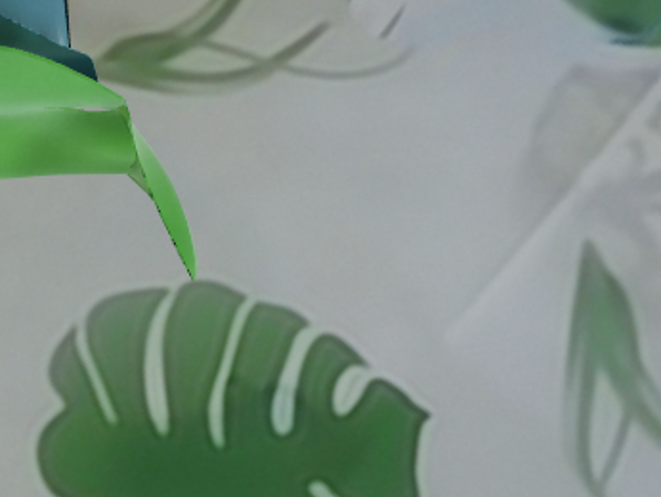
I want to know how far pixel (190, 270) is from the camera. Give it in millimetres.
approximately 288 mm
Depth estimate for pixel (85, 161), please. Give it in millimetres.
approximately 298 mm
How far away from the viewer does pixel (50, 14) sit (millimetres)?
approximately 278 mm
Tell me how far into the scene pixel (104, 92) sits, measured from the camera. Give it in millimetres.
approximately 218 mm
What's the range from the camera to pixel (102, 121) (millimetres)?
approximately 265 mm
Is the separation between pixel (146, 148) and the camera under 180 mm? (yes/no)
no
